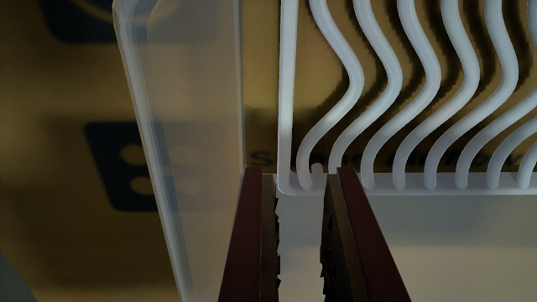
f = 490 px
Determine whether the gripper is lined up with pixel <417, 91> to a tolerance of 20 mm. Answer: No
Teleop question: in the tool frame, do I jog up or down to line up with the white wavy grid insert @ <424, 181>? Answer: down
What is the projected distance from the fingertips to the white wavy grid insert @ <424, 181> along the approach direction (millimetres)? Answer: 47
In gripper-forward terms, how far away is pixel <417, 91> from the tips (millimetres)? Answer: 49
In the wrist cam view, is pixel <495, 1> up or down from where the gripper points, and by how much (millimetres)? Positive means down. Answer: -39
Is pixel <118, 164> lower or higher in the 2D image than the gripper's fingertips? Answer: Higher
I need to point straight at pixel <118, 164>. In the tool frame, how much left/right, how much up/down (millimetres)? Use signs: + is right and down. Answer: -56, +20
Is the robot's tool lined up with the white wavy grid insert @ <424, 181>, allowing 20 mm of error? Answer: No
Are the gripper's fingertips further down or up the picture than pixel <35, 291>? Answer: Up
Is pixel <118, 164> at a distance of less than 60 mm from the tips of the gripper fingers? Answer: No
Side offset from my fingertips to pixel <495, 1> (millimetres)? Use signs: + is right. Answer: +43
